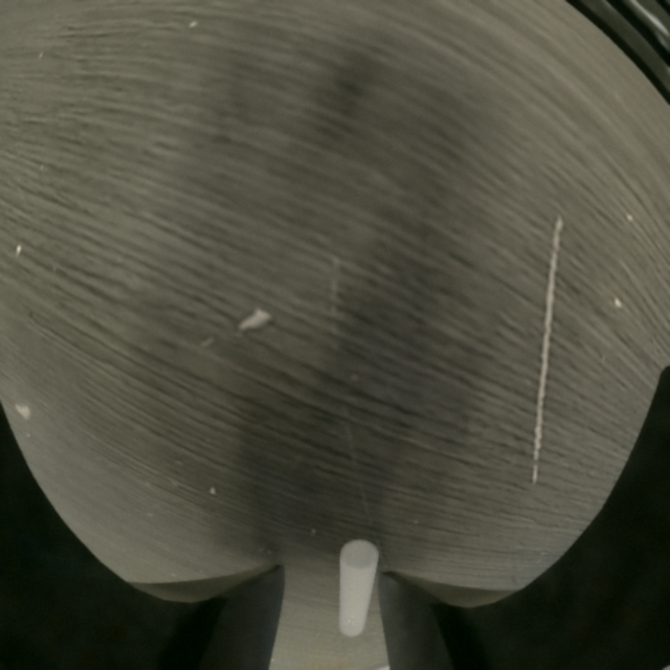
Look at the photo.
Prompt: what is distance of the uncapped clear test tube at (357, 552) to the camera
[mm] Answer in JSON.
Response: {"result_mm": 96}

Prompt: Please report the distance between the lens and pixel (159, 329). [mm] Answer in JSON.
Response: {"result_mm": 71}

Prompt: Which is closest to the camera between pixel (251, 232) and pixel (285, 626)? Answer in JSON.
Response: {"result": "pixel (251, 232)"}

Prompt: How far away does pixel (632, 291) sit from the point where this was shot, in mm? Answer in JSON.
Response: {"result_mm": 64}

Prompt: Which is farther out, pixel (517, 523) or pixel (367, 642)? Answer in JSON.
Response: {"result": "pixel (367, 642)"}

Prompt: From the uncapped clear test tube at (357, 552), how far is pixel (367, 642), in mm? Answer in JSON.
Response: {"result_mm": 118}

